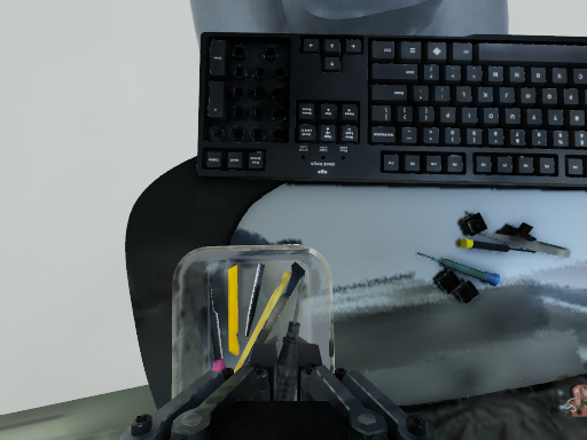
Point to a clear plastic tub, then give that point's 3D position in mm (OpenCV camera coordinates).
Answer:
[194, 330], at (-81, 91, 227)

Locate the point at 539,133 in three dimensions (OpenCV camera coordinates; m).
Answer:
(0.216, -0.076, 0.243)

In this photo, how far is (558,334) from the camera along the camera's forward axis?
0.251 metres

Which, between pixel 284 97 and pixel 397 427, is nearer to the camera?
pixel 397 427

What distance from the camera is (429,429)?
78 millimetres

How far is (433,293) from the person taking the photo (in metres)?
0.252

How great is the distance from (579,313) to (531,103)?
19.5cm

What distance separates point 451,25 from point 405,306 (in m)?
0.464

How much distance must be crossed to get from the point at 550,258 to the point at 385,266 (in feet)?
0.500

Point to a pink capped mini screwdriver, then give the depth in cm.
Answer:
[217,348], 23.3 cm

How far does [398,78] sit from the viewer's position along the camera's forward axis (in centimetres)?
24.5

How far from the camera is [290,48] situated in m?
0.255

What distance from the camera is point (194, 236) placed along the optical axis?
0.250 meters

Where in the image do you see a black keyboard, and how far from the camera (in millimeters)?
(541, 118), 248 millimeters

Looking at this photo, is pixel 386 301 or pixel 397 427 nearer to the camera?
pixel 397 427

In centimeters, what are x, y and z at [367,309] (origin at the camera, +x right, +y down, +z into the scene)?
(6.7, 8.2, 25.2)

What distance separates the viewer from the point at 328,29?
1.281 feet

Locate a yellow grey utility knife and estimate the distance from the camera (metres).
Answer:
(257, 337), 0.241 metres

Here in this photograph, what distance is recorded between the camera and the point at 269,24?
44.5cm

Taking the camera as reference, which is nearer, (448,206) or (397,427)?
(397,427)

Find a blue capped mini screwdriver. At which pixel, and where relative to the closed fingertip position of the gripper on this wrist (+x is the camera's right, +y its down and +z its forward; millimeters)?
(477, 273), offset (167, -36, 53)

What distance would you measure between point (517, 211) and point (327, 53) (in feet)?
0.747
